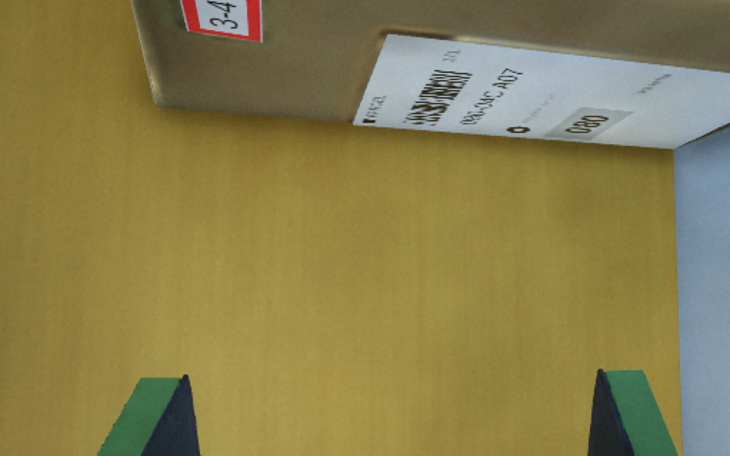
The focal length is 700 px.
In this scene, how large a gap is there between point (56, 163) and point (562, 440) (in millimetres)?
205

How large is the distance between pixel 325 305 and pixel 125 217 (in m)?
0.074

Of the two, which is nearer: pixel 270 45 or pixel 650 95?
pixel 270 45

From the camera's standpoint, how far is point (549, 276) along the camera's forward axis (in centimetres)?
26.8

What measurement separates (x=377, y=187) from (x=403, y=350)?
0.060m

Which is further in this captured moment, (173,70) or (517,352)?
(517,352)

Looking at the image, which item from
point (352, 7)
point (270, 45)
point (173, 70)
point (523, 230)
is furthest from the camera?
point (523, 230)

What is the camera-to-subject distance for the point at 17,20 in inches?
9.75

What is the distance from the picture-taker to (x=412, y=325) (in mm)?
256

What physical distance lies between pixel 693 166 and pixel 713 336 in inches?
2.68

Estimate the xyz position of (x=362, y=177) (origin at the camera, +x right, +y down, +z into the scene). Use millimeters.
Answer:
(-1, -18, 261)

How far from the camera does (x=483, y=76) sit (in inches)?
8.29

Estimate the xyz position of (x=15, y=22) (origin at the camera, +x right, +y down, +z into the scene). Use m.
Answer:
(-0.118, -0.070, 0.247)

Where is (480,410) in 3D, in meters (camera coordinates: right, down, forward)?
(0.043, 0.067, 0.256)

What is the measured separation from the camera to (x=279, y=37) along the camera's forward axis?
0.191 metres

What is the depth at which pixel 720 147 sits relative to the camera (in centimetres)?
26.1

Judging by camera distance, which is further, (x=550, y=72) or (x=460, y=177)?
(x=460, y=177)

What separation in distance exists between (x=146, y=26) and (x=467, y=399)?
0.537ft

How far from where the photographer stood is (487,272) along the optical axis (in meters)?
0.264

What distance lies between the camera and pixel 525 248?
0.268 m

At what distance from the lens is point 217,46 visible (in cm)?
19.8

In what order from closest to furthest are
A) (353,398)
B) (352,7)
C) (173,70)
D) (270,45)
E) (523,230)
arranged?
(352,7) → (270,45) → (173,70) → (353,398) → (523,230)

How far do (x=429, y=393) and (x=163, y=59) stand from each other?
14.3cm
